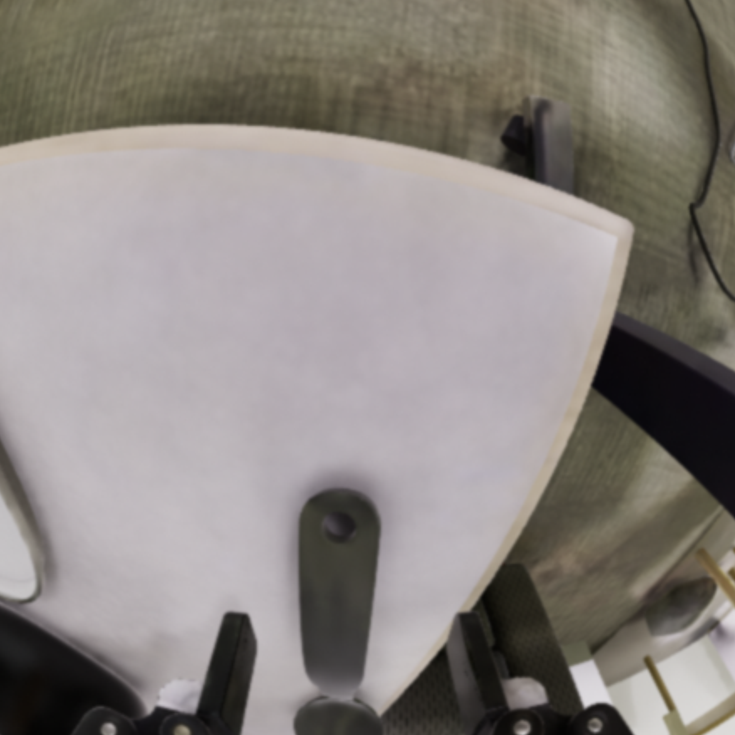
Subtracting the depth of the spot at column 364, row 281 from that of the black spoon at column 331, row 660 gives 2.7 cm.
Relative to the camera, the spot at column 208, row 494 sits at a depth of 11.3 cm.
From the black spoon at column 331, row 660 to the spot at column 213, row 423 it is 10.6 cm.
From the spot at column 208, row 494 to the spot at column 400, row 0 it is 64.2 cm.
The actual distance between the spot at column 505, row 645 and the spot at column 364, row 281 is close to 72.7 cm.
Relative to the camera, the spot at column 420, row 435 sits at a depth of 10.8 cm.
